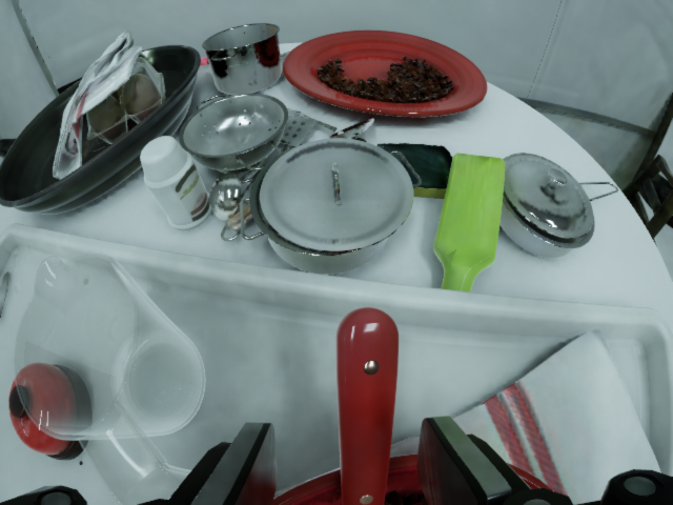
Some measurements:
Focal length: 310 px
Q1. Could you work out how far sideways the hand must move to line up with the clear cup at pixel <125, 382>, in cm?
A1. 7.5cm left

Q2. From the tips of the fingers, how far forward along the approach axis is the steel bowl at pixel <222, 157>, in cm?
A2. 13.6cm

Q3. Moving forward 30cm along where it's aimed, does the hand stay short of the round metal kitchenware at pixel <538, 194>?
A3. No

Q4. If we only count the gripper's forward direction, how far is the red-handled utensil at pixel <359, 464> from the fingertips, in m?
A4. 0.010m

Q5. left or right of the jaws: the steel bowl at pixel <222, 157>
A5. Left

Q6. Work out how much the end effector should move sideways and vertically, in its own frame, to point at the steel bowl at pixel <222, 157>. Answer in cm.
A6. 8.8cm left, 13.0cm up

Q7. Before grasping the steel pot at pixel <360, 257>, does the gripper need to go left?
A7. No

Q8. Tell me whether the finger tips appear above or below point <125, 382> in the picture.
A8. Below

